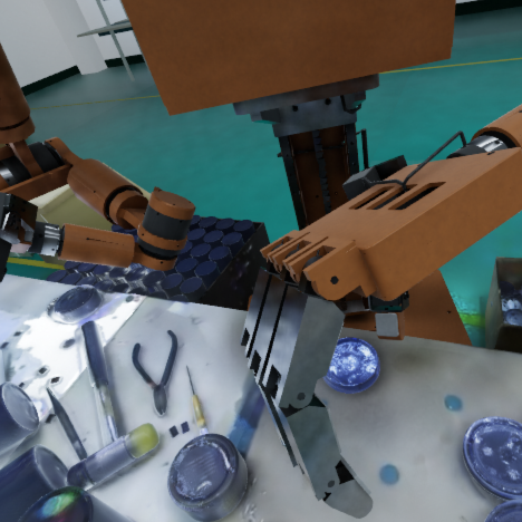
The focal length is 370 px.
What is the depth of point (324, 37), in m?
0.351
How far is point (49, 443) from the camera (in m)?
0.410
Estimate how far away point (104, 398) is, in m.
0.418
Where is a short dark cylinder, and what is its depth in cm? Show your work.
Pixel: (192, 480)
Opposite edges: (180, 449), (236, 505)
Span in pixels = √((236 − 180)² + (505 − 449)²) = 79 px
Real span ≈ 7.0 cm
Depth = focal length × real span ÷ span in pixels = 370 × 7.0 ÷ 79 = 32.8 cm
